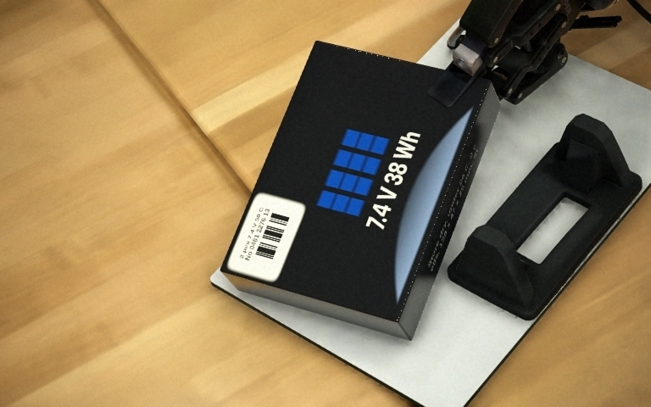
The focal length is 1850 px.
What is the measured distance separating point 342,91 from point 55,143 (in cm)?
24.3

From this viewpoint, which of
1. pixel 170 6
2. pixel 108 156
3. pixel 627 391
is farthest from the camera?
pixel 170 6

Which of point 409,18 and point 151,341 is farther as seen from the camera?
point 409,18

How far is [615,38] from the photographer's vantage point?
4.408 feet

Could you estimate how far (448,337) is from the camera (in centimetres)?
118.8

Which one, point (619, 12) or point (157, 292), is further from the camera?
point (619, 12)

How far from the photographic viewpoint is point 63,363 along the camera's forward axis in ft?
4.012

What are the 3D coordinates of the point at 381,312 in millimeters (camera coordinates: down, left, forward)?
(68, -35, 1158)

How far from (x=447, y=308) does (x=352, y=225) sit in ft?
0.273

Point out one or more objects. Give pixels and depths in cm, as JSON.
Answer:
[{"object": "black product box", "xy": [380, 209], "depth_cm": 118.6}]

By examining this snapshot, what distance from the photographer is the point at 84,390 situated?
3.958 feet

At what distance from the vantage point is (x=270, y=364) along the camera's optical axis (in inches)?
47.25

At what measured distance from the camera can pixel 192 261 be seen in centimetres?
126.3

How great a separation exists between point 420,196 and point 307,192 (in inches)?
3.01

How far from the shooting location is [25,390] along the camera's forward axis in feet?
3.979

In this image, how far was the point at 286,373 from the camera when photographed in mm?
1194

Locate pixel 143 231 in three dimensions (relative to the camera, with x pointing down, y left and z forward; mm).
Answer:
(20, 126, 1286)

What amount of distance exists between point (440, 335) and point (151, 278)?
20.7cm
